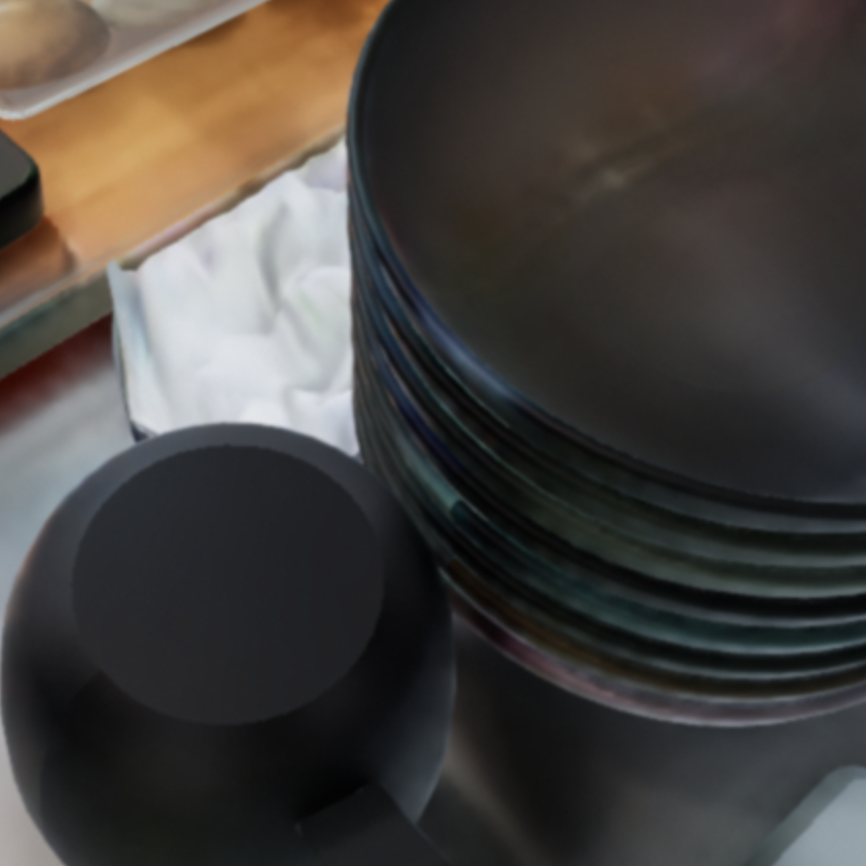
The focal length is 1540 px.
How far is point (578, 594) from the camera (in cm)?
37.8
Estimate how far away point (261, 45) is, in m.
0.58
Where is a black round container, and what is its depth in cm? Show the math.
Location: (182, 685)
Endpoints: (0, 686), (455, 670)
Size in pixels = √((455 - 0)² + (686 - 670)²) = 455 px
Physical size ≈ 10.6 cm
Distance = focal length · physical size / size in pixels = 1540 · 10.6 / 455 = 35.9 cm
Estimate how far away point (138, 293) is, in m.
0.52
